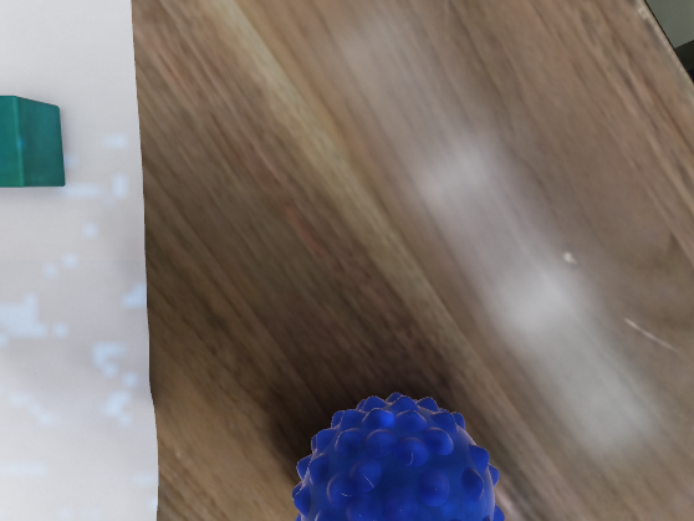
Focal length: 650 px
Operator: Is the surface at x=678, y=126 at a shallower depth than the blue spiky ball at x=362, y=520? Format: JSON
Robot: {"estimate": false}
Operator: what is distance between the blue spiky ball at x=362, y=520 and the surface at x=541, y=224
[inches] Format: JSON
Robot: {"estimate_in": 4.4}
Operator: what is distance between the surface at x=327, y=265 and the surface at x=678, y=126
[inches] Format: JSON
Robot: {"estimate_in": 4.9}
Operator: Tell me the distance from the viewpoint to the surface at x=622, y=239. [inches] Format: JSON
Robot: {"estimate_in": 8.4}
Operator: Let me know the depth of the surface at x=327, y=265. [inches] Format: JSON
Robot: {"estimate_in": 8.7}
